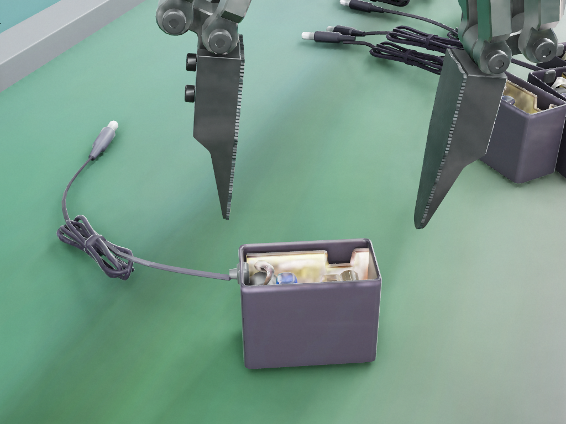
depth at the plug housing located at column 282, row 317 - 0.282 m
the plug housing located at column 282, row 317 aperture needed - 0.049 m
